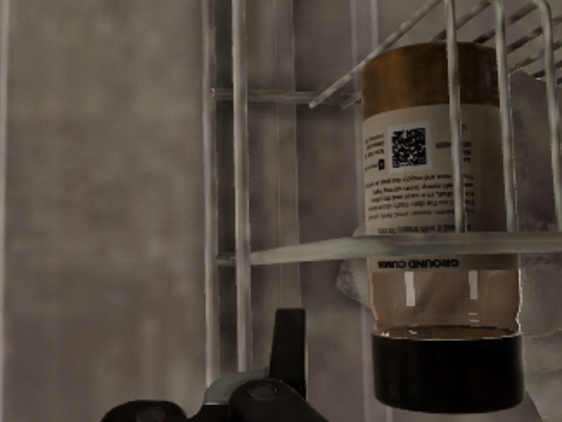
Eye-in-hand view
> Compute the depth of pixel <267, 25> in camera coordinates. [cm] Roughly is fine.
27 cm
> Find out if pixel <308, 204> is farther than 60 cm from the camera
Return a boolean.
False
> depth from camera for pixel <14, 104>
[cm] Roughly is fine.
25 cm
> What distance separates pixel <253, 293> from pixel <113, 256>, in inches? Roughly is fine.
2 in
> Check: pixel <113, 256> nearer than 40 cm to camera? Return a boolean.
True
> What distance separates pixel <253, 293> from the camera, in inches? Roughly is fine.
10 in
